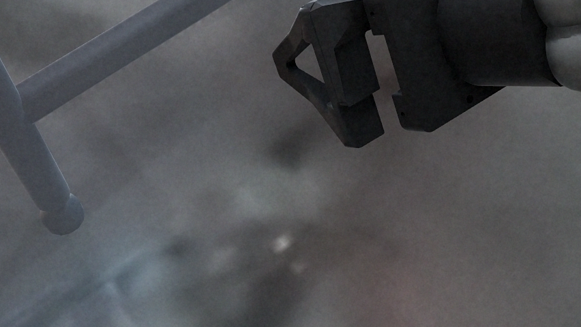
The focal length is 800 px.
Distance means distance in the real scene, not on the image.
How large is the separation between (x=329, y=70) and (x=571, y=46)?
0.324ft

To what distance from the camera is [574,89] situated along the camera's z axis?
1.030ft

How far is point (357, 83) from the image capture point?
1.135ft

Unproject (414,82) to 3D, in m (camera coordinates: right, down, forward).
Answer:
(0.052, -0.034, 0.334)

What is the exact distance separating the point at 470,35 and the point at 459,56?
13 mm

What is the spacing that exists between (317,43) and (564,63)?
10.0 centimetres

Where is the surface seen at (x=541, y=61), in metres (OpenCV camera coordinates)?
(0.097, -0.040, 0.309)

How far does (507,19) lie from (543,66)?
0.076 feet

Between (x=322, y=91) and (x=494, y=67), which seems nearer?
(x=494, y=67)

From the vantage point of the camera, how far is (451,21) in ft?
1.085

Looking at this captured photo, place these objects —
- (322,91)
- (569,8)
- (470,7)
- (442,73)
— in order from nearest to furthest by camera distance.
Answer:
(569,8)
(470,7)
(442,73)
(322,91)

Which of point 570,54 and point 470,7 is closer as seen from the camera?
point 570,54

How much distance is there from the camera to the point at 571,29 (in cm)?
29.9

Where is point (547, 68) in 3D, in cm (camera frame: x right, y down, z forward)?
(10.0, -3.7, 31.2)

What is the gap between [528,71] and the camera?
0.313 m

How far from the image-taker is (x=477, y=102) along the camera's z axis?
356 mm

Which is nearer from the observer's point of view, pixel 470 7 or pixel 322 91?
pixel 470 7

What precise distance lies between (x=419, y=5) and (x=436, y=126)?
0.052 meters

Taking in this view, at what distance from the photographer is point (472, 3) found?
0.322 m

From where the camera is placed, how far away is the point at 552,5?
0.972 ft

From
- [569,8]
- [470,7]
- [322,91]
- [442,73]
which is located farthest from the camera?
[322,91]

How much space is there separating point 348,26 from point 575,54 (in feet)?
0.297

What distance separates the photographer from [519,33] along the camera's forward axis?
0.997 ft
